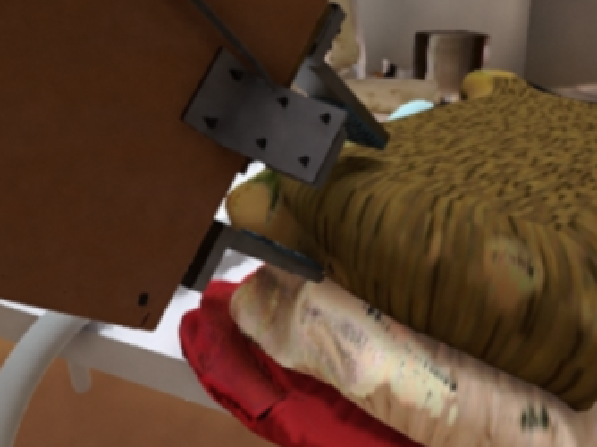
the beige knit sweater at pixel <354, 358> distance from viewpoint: 243 mm
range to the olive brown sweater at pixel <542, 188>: 241 mm
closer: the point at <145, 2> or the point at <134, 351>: the point at <145, 2>
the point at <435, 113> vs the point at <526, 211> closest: the point at <526, 211>
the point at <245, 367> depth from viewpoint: 327 mm
